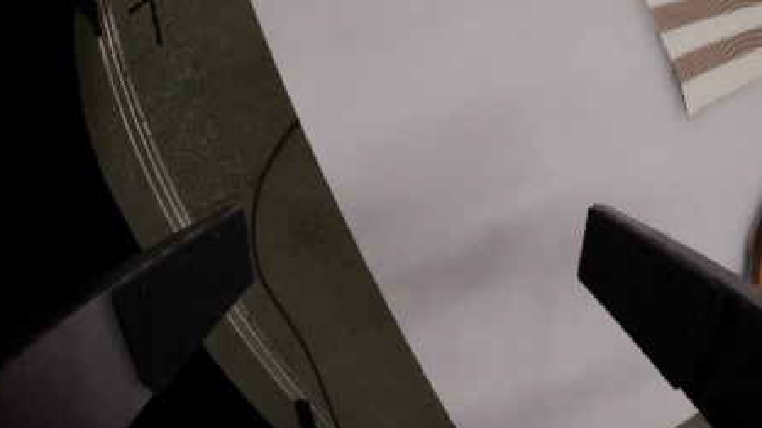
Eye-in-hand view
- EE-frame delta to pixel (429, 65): Right: 0.005 m / up: 0.052 m / forward: 0.034 m
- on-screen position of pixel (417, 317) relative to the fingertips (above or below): Below
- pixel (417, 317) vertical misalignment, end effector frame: Down: 0.047 m
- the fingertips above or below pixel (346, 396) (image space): Above
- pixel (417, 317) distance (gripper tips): 0.061 m
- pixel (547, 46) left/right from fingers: Right: 0.047 m
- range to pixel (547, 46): 0.110 m
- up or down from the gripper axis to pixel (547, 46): Up
